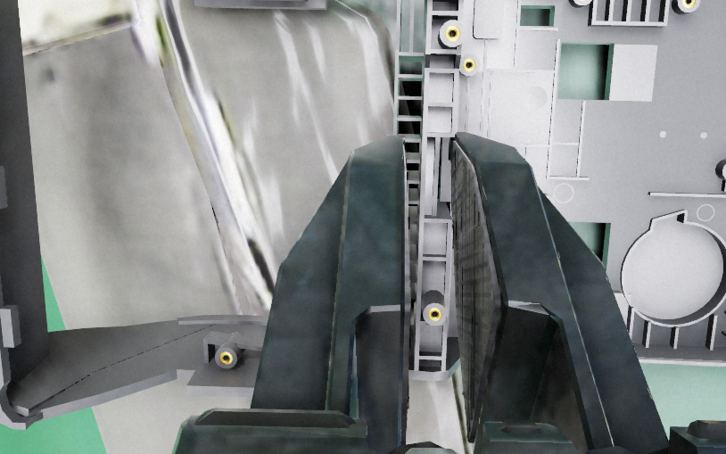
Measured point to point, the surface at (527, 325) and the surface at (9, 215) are 0.082 m apart.
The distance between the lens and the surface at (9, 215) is 0.096 m.
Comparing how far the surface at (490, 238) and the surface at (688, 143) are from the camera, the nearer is the surface at (490, 238).
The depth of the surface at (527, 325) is 0.058 m.
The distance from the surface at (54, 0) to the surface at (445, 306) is 0.101 m.
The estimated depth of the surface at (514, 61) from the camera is 0.115 m.
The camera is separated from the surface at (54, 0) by 0.125 m.
